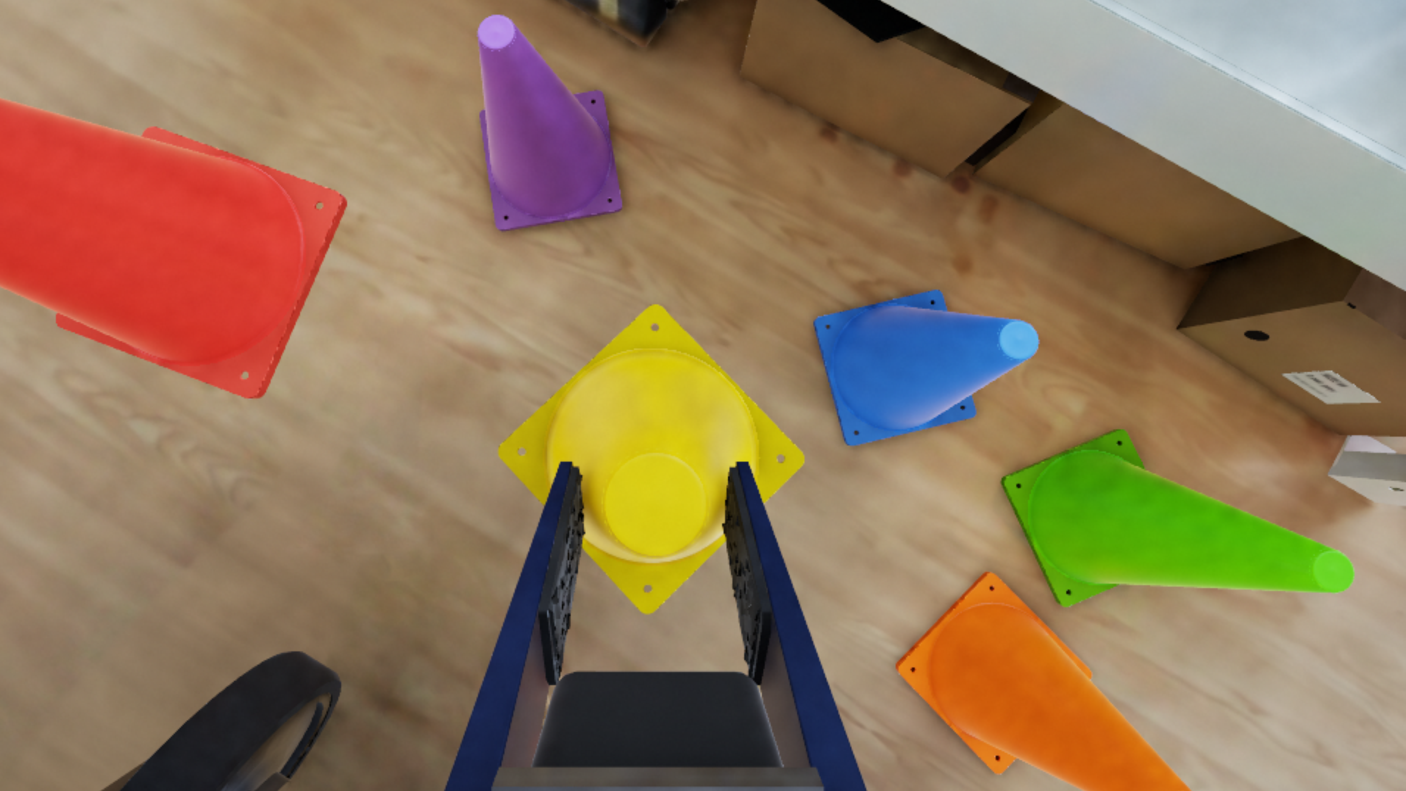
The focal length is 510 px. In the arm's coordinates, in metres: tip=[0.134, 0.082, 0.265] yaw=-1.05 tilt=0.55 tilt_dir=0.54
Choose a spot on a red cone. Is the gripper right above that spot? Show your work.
Red cone: pixel (180, 300)
Spot straight below the gripper: (657, 443)
Gap right in the image ≈ -0.230 m
Gap up in the image ≈ 0.082 m
Image right, in the arm's axes = (cos(yaw), sin(yaw)) = (cos(-1.05), sin(-1.05)) = (0.498, -0.867)
Image up, in the arm's axes = (-sin(yaw), cos(yaw)) = (0.867, 0.498)
Move = gap right × image right + gap up × image up = -0.230 × (0.498, -0.867) + 0.082 × (0.867, 0.498) = (-0.043, 0.240) m
New position = tip + move = (0.134, 0.082) + (-0.043, 0.240) = (0.091, 0.322) m
Length of the move = √((-0.043)² + 0.240²) = 0.244 m
Lined up (within 0.02 m)? 0.244 ≥ 0.02, so no
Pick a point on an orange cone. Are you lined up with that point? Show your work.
Orange cone: pixel (989, 641)
Spot straight below the gripper: (657, 443)
Gap right in the image ≈ 0.281 m
Gap up in the image ≈ -0.167 m
Image right, in the arm's axes = (cos(yaw), sin(yaw)) = (cos(-1.05), sin(-1.05)) = (0.498, -0.867)
Image up, in the arm's axes = (-sin(yaw), cos(yaw)) = (0.867, 0.498)
Move = gap right × image right + gap up × image up = 0.281 × (0.498, -0.867) + (-0.167) × (0.867, 0.498) = (-0.005, -0.327) m
New position = tip + move = (0.134, 0.082) + (-0.005, -0.327) = (0.129, -0.245) m
Length of the move = √((-0.005)² + (-0.327)²) = 0.327 m
Lined up (within 0.02 m)? 0.327 ≥ 0.02, so no
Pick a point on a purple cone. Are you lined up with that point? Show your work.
Purple cone: pixel (537, 165)
Spot straight below the gripper: (657, 443)
Gap right in the image ≈ -0.103 m
Gap up in the image ≈ 0.243 m
Image right, in the arm's axes = (cos(yaw), sin(yaw)) = (cos(-1.05), sin(-1.05)) = (0.498, -0.867)
Image up, in the arm's axes = (-sin(yaw), cos(yaw)) = (0.867, 0.498)
Move = gap right × image right + gap up × image up = -0.103 × (0.498, -0.867) + 0.243 × (0.867, 0.498) = (0.159, 0.210) m
New position = tip + move = (0.134, 0.082) + (0.159, 0.210) = (0.293, 0.292) m
Length of the move = √(0.159² + 0.210²) = 0.263 m
Lined up (within 0.02 m)? 0.263 ≥ 0.02, so no
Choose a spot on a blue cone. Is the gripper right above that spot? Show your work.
Blue cone: pixel (915, 341)
Spot straight below the gripper: (657, 443)
Gap right in the image ≈ 0.199 m
Gap up in the image ≈ 0.082 m
Image right, in the arm's axes = (cos(yaw), sin(yaw)) = (cos(-1.05), sin(-1.05)) = (0.498, -0.867)
Image up, in the arm's axes = (-sin(yaw), cos(yaw)) = (0.867, 0.498)
Move = gap right × image right + gap up × image up = 0.199 × (0.498, -0.867) + 0.082 × (0.867, 0.498) = (0.170, -0.132) m
New position = tip + move = (0.134, 0.082) + (0.170, -0.132) = (0.304, -0.050) m
Length of the move = √(0.170² + (-0.132)²) = 0.215 m
Lined up (within 0.02 m)? 0.215 ≥ 0.02, so no
